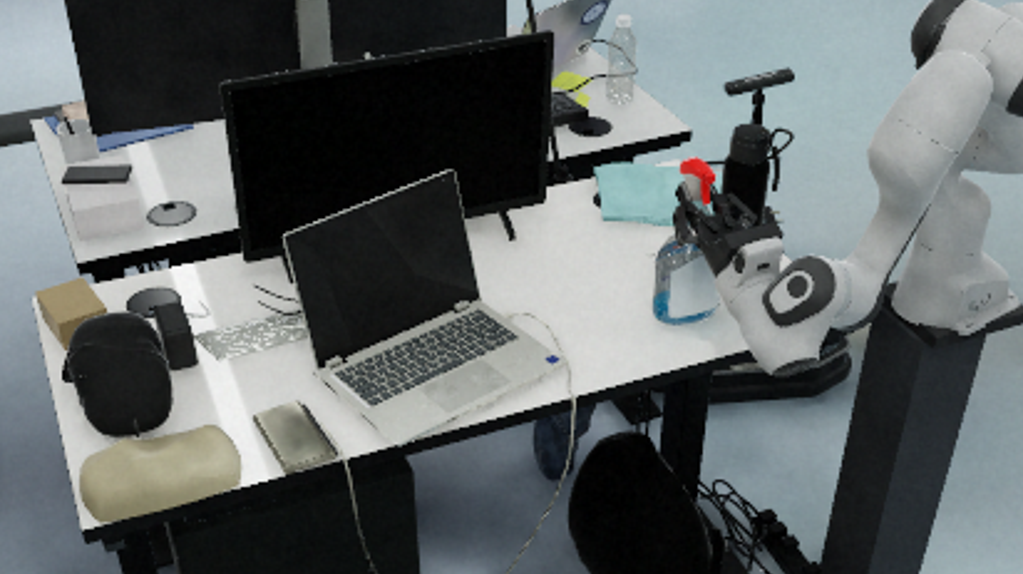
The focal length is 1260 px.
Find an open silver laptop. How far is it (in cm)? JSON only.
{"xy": [353, 289], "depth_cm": 195.2}
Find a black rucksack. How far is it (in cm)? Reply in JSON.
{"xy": [639, 508], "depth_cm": 246.8}
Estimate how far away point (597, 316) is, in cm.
208.0
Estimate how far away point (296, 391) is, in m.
1.92
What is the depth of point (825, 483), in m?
2.90
